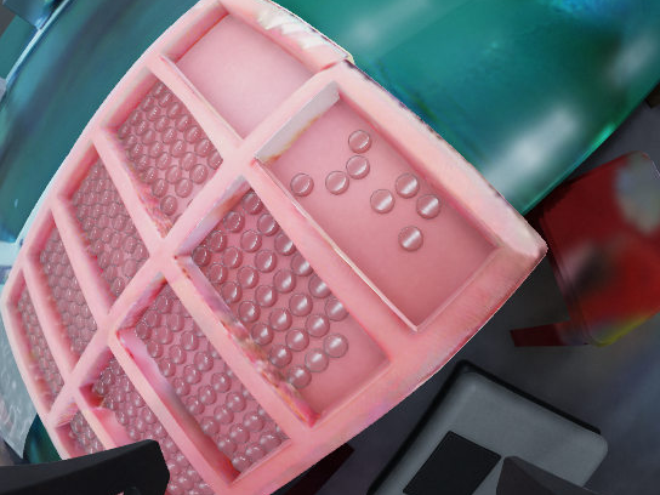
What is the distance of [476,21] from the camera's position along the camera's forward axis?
0.657ft

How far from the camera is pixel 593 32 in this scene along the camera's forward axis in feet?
0.575

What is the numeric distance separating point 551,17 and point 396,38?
124 millimetres

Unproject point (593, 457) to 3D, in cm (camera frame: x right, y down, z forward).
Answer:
(61.7, 52.3, 56.8)

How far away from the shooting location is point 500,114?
19.1 cm

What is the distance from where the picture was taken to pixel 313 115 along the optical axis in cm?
20.8

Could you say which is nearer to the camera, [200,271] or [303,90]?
[303,90]

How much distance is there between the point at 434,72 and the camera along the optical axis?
0.204 meters

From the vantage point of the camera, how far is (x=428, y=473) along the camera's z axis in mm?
668

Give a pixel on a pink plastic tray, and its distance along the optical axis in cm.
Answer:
[182, 221], 20.8 cm

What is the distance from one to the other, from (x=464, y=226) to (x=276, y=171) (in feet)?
0.392

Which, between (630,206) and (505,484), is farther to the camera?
(630,206)

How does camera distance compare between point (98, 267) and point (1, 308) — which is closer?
point (98, 267)

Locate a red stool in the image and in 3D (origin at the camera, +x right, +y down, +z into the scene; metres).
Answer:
(649,265), at (0.526, 0.034, 0.409)

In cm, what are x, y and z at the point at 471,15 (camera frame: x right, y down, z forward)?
(9.9, -17.0, 20.1)

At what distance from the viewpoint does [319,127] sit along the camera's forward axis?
21.3 centimetres

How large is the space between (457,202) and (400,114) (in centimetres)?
5.6

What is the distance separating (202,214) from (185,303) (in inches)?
2.19

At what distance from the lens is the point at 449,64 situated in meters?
0.202
